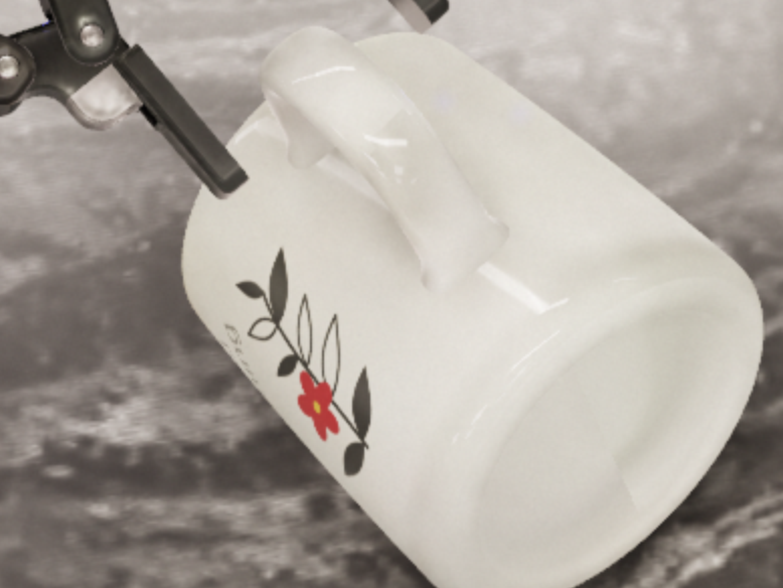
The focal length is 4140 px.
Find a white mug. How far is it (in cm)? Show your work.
Position in the image: (544, 331)
Endpoints: (231, 140), (682, 500)
Apparent span = sqrt((682 - 231)^2 + (500 - 140)^2) = 577 px
True span: about 13.4 cm
Distance from the camera = focal length * true span / apparent span = 4140 * 13.4 / 577 = 96.1 cm
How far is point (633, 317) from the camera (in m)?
0.908
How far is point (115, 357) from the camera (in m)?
1.028
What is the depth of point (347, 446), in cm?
92.6
